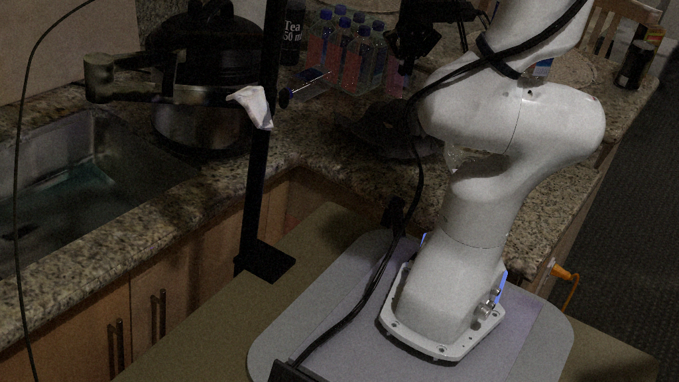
Question: Out of the grey towel located at (365, 128) and point (277, 380), which one is the farther away?
Answer: The grey towel located at (365, 128).

Question: Between point (444, 229) and point (466, 34), which is nearer the lens?
Answer: Point (444, 229).

Question: Looking from the camera, how much further away is point (351, 223) than point (446, 232)? [inches]
Answer: 11.7 inches.

